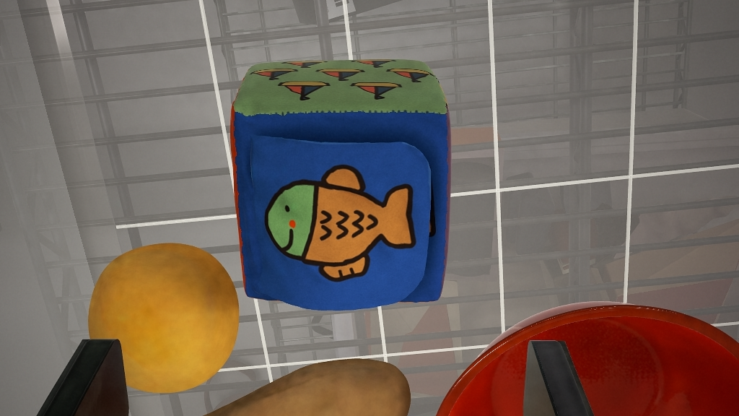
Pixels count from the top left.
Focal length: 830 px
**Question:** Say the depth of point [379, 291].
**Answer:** Approximately 30.3 cm

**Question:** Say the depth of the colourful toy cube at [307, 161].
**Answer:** Approximately 28.4 cm

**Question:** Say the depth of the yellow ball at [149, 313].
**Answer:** Approximately 34.3 cm

